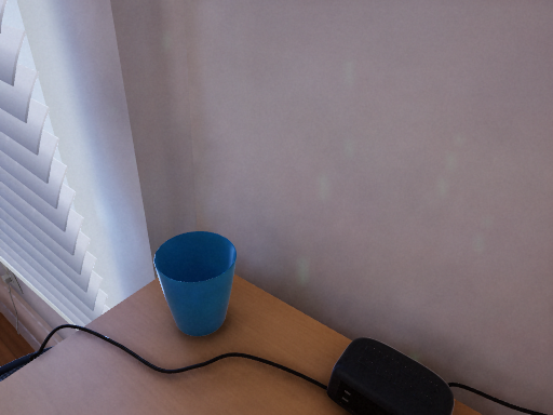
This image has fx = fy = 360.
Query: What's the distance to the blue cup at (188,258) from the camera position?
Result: 15.0 inches
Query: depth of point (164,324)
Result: 14.7 inches
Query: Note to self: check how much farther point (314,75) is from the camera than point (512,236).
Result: 1.7 inches
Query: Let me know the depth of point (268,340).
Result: 14.3 inches
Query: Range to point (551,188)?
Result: 9.8 inches
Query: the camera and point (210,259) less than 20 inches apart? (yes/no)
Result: Yes
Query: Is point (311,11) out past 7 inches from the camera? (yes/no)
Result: Yes
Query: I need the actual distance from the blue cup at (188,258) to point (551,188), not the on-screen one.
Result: 12.6 inches
